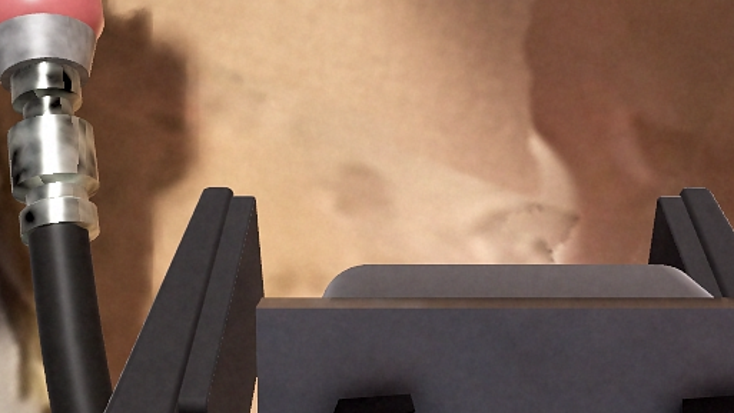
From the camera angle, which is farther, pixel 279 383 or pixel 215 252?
pixel 215 252

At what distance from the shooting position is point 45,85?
0.22m

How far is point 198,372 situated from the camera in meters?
0.11

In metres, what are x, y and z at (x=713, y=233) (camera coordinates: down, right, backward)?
(0.003, 0.044, -0.133)

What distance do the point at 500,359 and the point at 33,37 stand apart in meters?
0.19

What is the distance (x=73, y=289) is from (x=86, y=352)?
0.01 meters

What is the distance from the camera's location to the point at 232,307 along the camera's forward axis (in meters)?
0.13

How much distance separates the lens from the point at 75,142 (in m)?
0.22

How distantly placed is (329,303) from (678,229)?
94 millimetres

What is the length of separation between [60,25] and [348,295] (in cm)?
18.0

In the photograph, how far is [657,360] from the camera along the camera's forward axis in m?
0.05

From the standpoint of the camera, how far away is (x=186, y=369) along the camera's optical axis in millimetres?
115

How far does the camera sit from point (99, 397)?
20.0cm

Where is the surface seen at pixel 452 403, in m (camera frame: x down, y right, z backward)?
(0.009, 0.004, -0.050)

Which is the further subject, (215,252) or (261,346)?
(215,252)

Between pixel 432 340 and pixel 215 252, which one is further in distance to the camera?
pixel 215 252

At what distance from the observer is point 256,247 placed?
0.15 metres

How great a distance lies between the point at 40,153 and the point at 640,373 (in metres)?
0.18

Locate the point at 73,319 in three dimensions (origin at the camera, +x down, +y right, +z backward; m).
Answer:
(0.021, -0.055, -0.203)

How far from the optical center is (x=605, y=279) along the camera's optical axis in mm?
62
